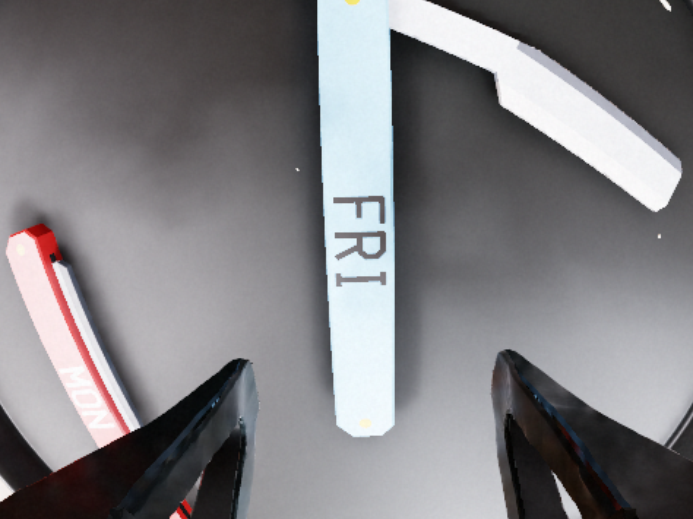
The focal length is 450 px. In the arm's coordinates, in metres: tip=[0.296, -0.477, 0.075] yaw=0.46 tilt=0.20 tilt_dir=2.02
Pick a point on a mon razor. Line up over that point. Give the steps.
Mon razor: at (104, 411)
Where the gripper would land: (373, 328)
Gap right in the picture ≈ -0.097 m
Gap up in the picture ≈ -0.039 m
Picture right, in the arm's axes = (cos(yaw), sin(yaw)) = (cos(0.46), sin(0.46)) = (0.896, 0.444)
Picture up, in the arm's axes = (-sin(yaw), cos(yaw)) = (-0.444, 0.896)
Move = gap right · picture right + gap up · picture up = -0.097 · (0.896, 0.444) + (-0.039) · (-0.444, 0.896) = (-0.070, -0.078) m
New position = tip + move = (0.296, -0.477) + (-0.070, -0.078) = (0.226, -0.555) m
Length of the move = √((-0.070)² + (-0.078)²) = 0.105 m
Lined up before moving (within 0.02 m)? 0.105 ≥ 0.02, so no
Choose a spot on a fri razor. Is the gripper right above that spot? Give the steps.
Fri razor: at (357, 220)
Where the gripper would land: (373, 328)
Gap right in the picture ≈ -0.003 m
Gap up in the picture ≈ 0.030 m
Picture right, in the arm's axes = (cos(yaw), sin(yaw)) = (cos(0.46), sin(0.46)) = (0.896, 0.444)
Picture up, in the arm's axes = (-sin(yaw), cos(yaw)) = (-0.444, 0.896)
Move = gap right · picture right + gap up · picture up = -0.003 · (0.896, 0.444) + 0.030 · (-0.444, 0.896) = (-0.016, 0.026) m
New position = tip + move = (0.296, -0.477) + (-0.016, 0.026) = (0.280, -0.451) m
Length of the move = √((-0.016)² + 0.026²) = 0.031 m
Lined up (within 0.02 m)? 0.031 ≥ 0.02, so no
